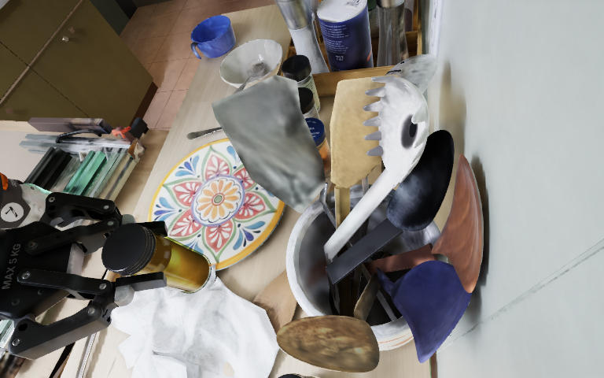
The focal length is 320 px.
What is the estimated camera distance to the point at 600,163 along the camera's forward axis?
2.52 inches

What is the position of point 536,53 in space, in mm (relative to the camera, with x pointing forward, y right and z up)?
(96, 70, 40)

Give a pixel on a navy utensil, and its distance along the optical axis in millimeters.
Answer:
(425,303), 210 millimeters

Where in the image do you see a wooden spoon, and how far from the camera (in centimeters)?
(321,346), 18.7 centimeters

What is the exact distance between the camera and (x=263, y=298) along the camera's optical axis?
46.1 cm

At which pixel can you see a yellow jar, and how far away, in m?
[185,269], 0.314 m

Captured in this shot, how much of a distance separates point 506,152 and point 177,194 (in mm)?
574

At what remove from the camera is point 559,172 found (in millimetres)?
81

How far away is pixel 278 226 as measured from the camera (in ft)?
1.724

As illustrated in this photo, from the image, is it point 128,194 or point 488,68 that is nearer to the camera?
point 488,68

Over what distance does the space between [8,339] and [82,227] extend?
48.3 centimetres

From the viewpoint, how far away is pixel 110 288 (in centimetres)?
26.1

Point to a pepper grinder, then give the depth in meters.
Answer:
(394, 33), 0.552 meters

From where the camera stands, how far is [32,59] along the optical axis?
5.341 ft

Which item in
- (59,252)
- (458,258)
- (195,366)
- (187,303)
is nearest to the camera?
(458,258)

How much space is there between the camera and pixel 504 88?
0.416 ft

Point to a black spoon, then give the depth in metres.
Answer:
(403,208), 0.265 metres

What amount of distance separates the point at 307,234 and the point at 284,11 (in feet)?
1.276

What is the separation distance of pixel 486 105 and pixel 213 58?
2.596ft

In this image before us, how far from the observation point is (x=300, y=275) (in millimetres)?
306

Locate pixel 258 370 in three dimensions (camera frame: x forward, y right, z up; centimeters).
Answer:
(41.1, -5.6, -23.2)

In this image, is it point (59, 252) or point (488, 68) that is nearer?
point (488, 68)

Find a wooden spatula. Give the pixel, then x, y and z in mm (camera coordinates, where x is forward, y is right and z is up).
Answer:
[348,126], at (248, 35, 48)
